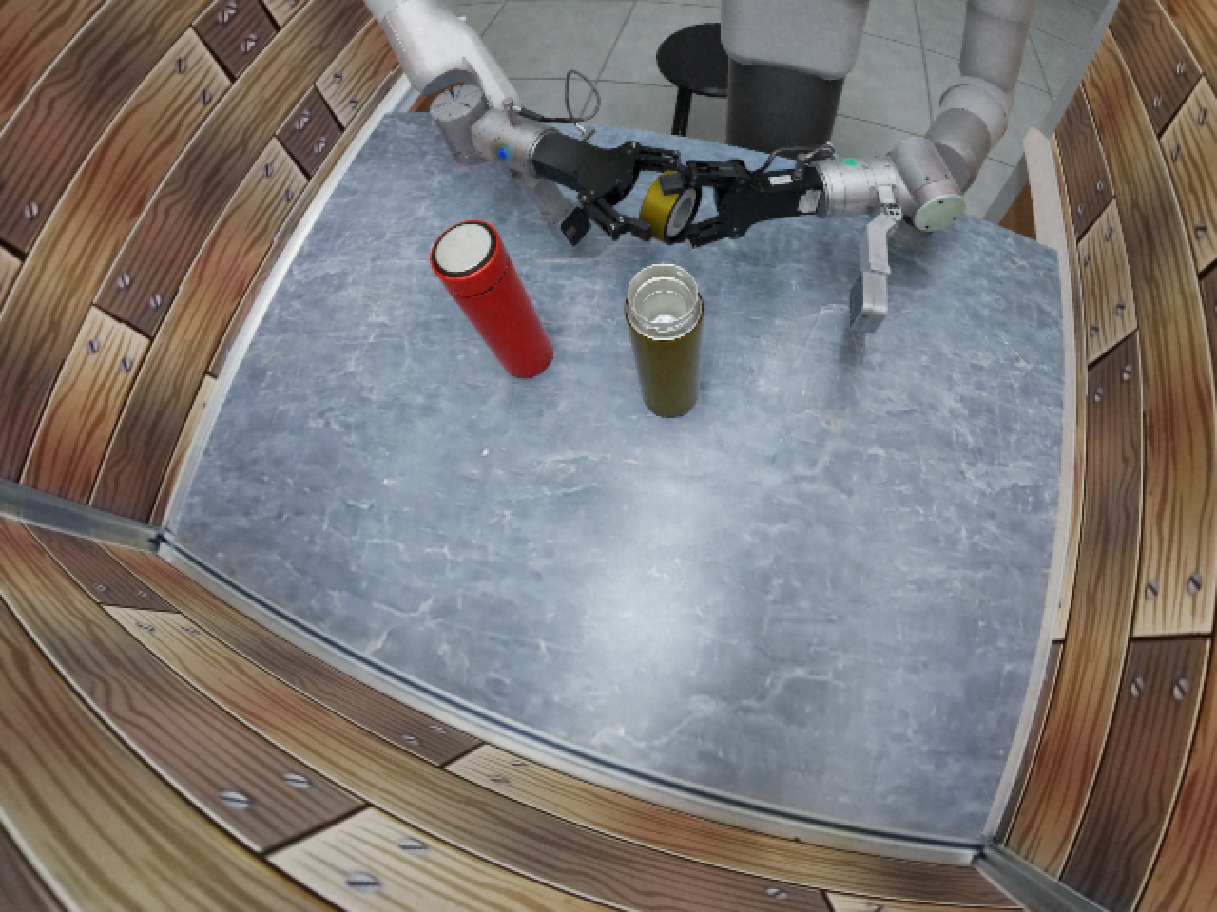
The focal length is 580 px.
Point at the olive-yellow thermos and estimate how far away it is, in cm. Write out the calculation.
Position in the image: (674, 382)
Edge pixels: (629, 341), (701, 341)
Apparent size = 701 − 629 = 72 px
Real size ≈ 6.1 cm
Distance from the camera = focal length × real size ÷ apparent size = 580 × 6.1 ÷ 72 = 49.1 cm
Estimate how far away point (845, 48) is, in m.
0.542
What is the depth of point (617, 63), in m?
1.794
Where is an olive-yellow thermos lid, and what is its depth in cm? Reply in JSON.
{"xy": [676, 209], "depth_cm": 47.4}
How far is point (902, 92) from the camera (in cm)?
162.8
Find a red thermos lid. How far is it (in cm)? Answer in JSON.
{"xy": [470, 257], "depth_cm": 46.4}
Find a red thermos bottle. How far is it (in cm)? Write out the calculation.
Position in the image: (516, 329)
Edge pixels: (483, 339), (535, 307)
Apparent size = √((535 − 483)² + (339 − 307)²) = 61 px
Real size ≈ 6.4 cm
Distance from the camera = focal length × real size ÷ apparent size = 580 × 6.4 ÷ 61 = 60.9 cm
